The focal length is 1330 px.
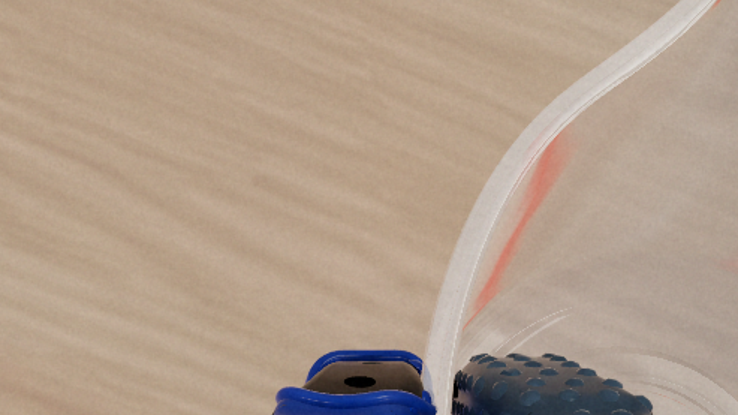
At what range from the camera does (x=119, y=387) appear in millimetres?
208

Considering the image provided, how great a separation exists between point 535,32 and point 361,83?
32mm

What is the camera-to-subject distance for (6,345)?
20.8cm

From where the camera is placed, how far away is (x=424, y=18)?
0.762 feet

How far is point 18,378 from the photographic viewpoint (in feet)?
0.68

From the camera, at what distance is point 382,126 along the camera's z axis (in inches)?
8.90

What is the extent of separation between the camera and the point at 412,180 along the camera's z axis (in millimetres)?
224

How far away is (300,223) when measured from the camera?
220mm

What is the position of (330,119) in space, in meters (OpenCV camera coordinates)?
(-0.007, -0.015, 0.225)

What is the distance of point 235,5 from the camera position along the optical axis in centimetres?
22.8

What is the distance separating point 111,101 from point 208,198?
2.3 centimetres

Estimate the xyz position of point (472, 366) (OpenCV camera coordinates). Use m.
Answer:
(0.009, 0.014, 0.114)

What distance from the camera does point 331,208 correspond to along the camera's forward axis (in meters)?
0.22

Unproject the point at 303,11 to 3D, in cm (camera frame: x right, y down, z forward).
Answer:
(-1.1, -3.4, 23.0)
